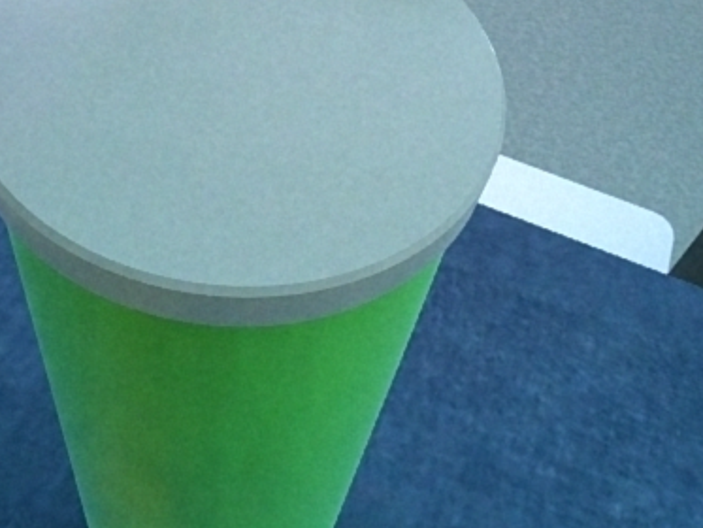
**Question:** From this vantage point, how far off is the point at [504, 374]? Don't use digits.
**Answer:** Thirty-four centimetres.

**Question:** Camera distance of the point at [142, 183]? Don't use digits.
**Answer:** Eleven centimetres.

**Question:** which is nearer, the point at [32, 304] or the point at [338, 300]
**Answer:** The point at [338, 300].

**Question:** From where this photo was taken, how far away is the point at [547, 108]? Don't use digits.
**Answer:** One hundred forty-five centimetres.

**Question:** Work out how far the point at [155, 55] is from the camera's viewpoint. Don't use digits.
**Answer:** Twelve centimetres.

